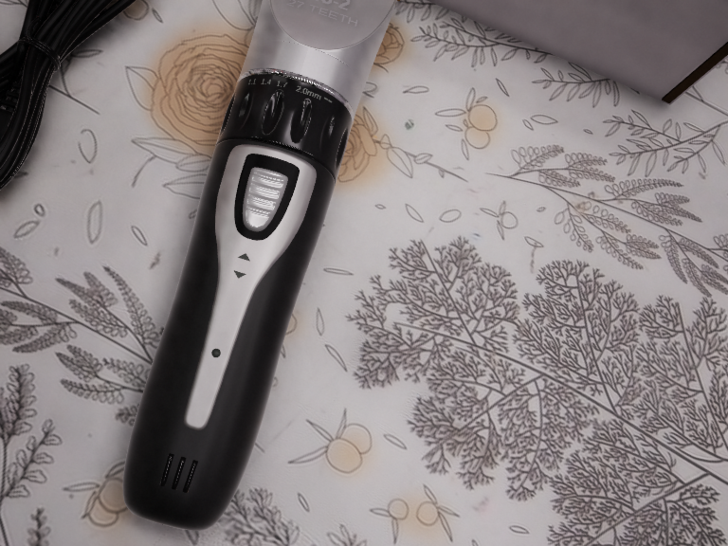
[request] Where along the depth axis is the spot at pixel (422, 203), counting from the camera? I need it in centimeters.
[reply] 27.6 cm
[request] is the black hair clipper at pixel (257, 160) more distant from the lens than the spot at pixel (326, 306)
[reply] No
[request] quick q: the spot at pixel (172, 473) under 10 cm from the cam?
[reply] No
